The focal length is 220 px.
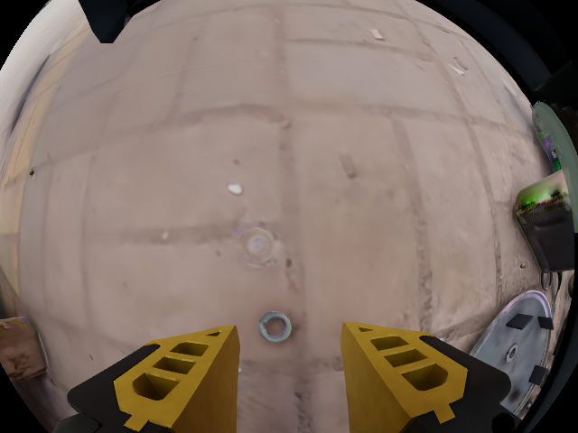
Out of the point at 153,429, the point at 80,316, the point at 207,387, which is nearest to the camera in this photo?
the point at 153,429

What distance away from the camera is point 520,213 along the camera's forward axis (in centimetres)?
14.1

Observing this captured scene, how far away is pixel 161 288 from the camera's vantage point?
145mm

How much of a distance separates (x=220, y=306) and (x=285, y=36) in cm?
26.9

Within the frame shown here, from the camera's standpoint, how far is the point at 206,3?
21.3 cm

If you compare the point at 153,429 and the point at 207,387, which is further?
the point at 207,387

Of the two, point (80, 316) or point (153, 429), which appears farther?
point (80, 316)

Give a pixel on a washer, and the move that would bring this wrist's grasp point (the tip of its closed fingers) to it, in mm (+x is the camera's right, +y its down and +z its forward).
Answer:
(283, 316), offset (-4, 18, 54)

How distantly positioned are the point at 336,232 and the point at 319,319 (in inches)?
2.45

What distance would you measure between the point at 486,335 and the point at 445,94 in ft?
0.80

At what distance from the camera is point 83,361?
0.13 m

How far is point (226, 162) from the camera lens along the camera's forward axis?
161 mm

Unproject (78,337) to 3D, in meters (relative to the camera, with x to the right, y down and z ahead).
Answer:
(-0.220, 0.127, 0.132)

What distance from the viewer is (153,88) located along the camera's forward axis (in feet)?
0.59

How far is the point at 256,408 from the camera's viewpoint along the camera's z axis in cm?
12.7

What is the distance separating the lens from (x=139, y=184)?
159 mm

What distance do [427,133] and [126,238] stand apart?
0.28m

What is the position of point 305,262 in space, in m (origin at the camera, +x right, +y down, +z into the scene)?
(0.011, 0.031, 0.148)
